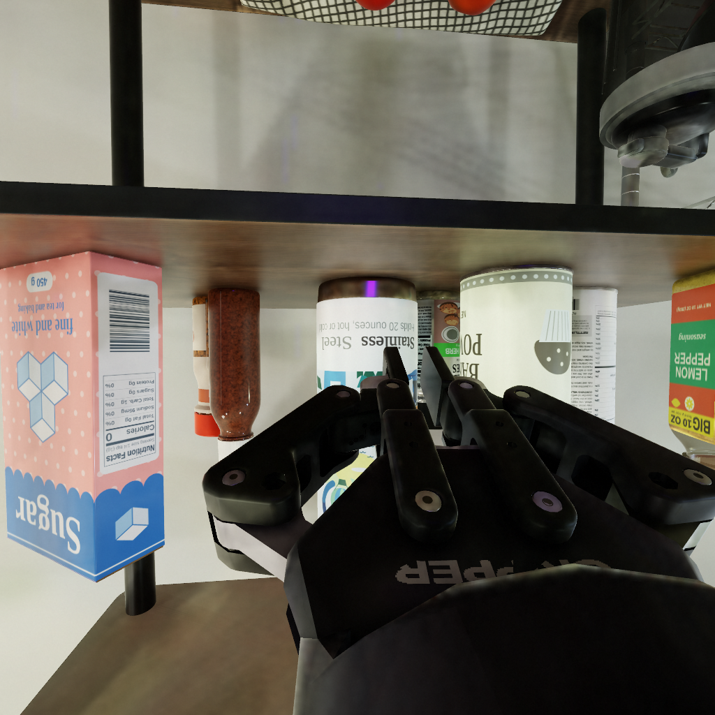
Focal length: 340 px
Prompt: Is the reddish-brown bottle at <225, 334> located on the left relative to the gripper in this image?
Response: yes

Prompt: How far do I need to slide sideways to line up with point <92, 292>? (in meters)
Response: left: 0.157 meters

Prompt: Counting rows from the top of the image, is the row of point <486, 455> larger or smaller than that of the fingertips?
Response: larger

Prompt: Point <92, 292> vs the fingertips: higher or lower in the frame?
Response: higher

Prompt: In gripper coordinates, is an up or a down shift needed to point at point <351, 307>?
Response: up

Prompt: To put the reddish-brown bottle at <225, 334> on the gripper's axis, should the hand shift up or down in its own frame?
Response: down

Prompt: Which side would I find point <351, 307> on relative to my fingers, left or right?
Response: left

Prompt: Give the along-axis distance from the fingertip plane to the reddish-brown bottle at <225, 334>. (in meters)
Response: 0.101 meters

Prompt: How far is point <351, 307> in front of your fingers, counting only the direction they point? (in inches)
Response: 2.7 inches

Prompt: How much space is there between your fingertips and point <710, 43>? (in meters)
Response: 0.304 meters

